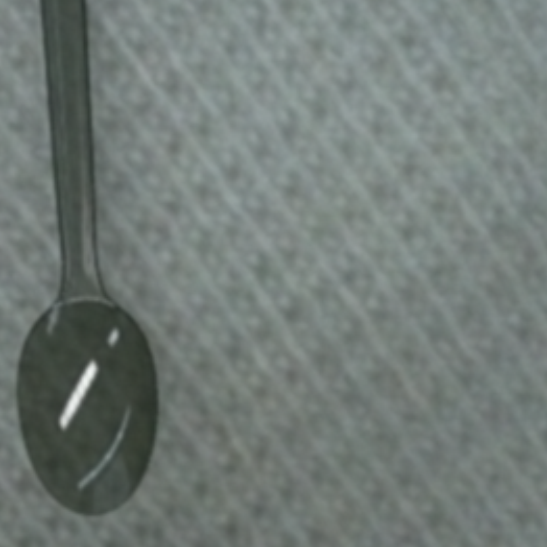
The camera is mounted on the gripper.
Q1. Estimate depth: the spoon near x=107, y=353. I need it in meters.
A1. Approximately 0.218 m

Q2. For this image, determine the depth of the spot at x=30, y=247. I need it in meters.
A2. Approximately 0.222 m

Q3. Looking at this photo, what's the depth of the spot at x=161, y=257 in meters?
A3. Approximately 0.221 m

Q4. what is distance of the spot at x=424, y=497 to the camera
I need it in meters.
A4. Approximately 0.217 m

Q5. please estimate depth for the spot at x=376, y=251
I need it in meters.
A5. Approximately 0.220 m

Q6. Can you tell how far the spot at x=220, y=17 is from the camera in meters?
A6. Approximately 0.224 m

